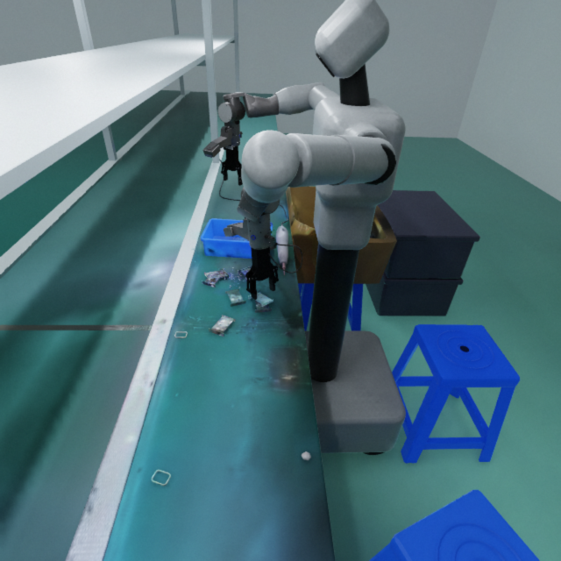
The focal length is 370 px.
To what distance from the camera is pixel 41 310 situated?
3.310 ft

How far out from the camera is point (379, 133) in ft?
2.640

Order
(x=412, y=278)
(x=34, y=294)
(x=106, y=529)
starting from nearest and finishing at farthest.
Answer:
(x=106, y=529)
(x=34, y=294)
(x=412, y=278)

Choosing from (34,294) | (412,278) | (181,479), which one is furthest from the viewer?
(412,278)

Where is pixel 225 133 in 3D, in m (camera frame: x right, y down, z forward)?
(-0.202, -0.541, 1.377)

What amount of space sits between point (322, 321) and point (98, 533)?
2.828 feet

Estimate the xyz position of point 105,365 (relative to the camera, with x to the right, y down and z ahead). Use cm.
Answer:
(-40.3, 19.5, 86.1)

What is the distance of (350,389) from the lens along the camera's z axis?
4.675 ft

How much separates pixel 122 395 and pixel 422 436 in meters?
1.097

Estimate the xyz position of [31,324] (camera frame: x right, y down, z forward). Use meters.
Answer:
(-0.643, 0.114, 0.963)

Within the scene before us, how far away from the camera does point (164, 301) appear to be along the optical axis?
1.040 metres

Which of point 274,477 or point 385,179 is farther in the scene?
point 385,179

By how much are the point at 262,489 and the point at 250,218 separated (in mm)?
565

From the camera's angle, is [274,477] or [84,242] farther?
[84,242]

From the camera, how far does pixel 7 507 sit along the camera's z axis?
1.993 feet

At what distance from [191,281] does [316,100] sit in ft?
2.408

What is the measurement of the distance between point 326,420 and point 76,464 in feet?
2.785

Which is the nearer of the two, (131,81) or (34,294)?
(131,81)

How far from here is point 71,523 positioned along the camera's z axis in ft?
1.943

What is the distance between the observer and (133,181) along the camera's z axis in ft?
5.932

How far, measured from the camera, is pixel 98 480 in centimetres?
63.6

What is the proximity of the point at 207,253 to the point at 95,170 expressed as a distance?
1067mm

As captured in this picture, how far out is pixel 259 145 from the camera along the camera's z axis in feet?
1.794
